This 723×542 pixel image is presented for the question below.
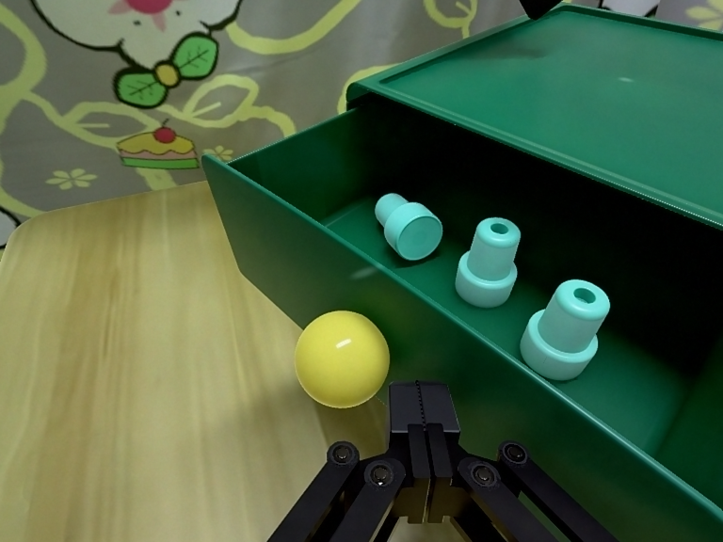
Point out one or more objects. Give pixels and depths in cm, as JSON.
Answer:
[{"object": "mint green stepped cylinder", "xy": [417, 224], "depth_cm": 20.0}]

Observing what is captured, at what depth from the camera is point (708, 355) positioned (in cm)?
17.1

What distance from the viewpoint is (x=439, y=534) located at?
0.876 ft

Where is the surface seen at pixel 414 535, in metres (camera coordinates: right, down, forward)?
(0.034, 0.171, 0.267)

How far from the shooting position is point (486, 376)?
104mm

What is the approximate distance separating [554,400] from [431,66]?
18.9 centimetres

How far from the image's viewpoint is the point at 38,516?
27.7 cm

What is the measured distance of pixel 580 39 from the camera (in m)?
0.25

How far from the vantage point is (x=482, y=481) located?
8.9 cm

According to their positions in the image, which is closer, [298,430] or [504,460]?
[504,460]

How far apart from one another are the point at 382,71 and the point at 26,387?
14.76 inches

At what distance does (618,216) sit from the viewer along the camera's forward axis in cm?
24.1

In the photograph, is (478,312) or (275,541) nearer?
(275,541)

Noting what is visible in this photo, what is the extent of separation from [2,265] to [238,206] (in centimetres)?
43.9

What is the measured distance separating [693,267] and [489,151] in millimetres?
142

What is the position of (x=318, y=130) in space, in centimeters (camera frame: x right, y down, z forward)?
(-2.1, -6.7, 19.8)

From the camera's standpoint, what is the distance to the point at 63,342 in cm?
37.5
